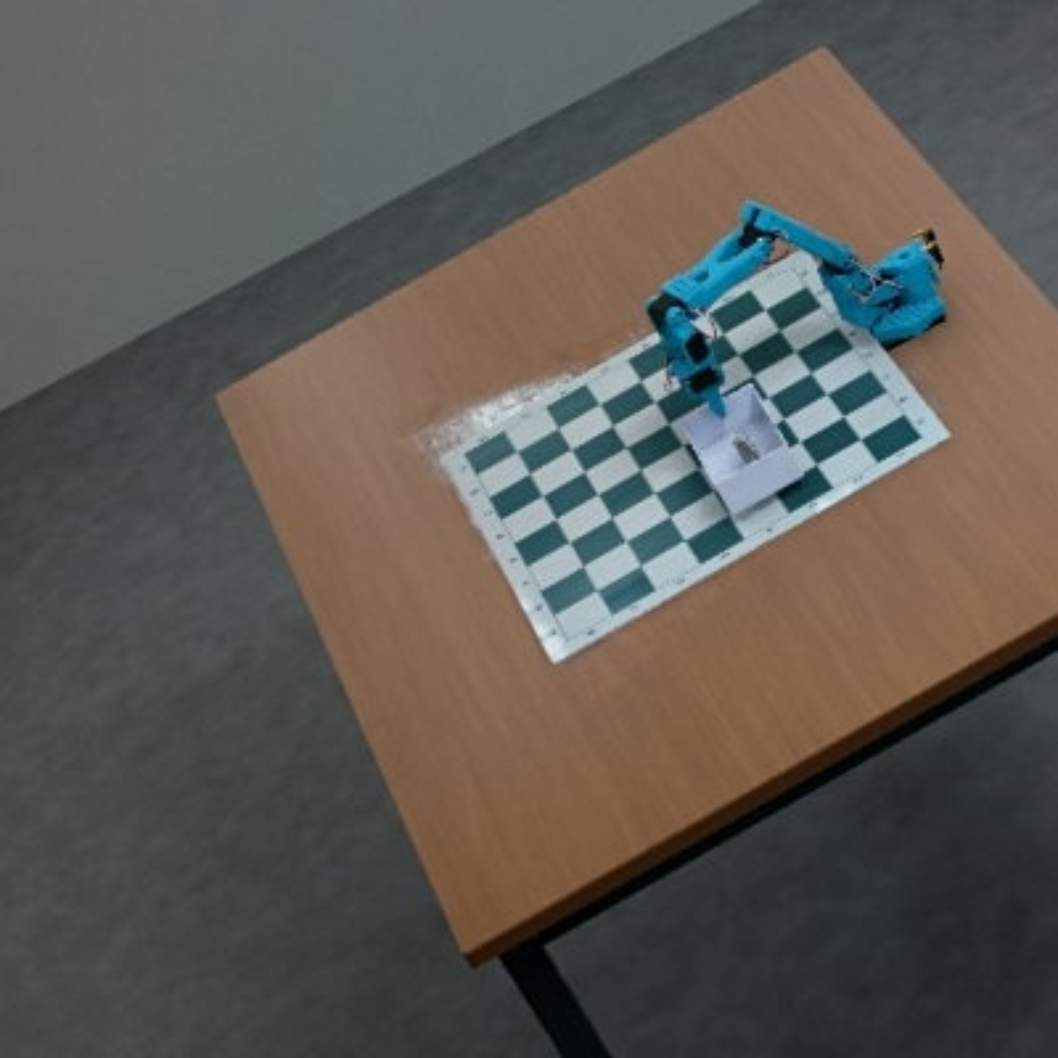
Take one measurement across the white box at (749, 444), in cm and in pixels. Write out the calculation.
Actual size ≈ 9.4 cm
Edge pixels: (706, 469), (777, 429)
Size in pixels = √((777 − 706)² + (469 − 429)²) = 81 px
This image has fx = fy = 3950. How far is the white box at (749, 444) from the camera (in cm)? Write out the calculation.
Depth = focal length × actual size / size in pixels = 3950 × 9.4 / 81 = 458.4 cm
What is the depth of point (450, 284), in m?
5.119
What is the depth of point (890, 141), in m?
4.917
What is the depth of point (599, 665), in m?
4.355
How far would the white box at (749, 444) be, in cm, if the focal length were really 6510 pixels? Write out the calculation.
Depth = focal length × actual size / size in pixels = 6510 × 9.4 / 81 = 755.5 cm
